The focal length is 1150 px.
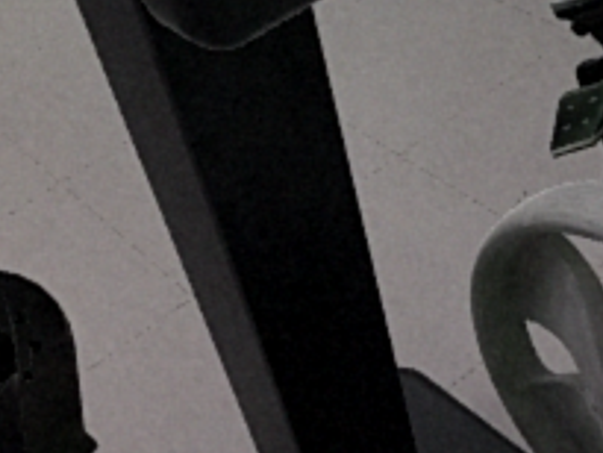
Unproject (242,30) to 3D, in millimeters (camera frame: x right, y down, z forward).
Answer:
(-41, -136, 817)

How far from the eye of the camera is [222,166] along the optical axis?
104.0 centimetres

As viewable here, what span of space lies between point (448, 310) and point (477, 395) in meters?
0.23

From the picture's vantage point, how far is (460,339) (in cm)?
224.6

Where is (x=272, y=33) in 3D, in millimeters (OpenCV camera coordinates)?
(-25, -166, 1008)

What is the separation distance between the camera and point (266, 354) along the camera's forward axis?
119.7 centimetres

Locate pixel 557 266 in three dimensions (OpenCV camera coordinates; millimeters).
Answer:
(150, 23, 668)

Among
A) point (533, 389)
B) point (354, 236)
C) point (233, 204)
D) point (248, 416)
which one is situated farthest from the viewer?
point (248, 416)

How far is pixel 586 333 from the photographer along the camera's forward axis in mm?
652

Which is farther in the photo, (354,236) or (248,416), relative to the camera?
(248,416)

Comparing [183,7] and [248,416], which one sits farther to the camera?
[248,416]

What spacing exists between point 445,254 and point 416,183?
9.74 inches

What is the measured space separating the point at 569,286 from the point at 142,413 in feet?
5.63

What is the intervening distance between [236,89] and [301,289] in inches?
10.04

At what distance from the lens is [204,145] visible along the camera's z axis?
3.335 ft

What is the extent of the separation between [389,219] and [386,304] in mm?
259

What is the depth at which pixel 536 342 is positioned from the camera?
86.56 inches

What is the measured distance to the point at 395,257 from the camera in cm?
245.5

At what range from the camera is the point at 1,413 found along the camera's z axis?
54.3 centimetres

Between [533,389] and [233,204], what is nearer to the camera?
[533,389]

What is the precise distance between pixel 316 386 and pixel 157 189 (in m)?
0.29

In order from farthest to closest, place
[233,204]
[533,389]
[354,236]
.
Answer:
[354,236] > [233,204] > [533,389]

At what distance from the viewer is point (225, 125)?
102.1 centimetres
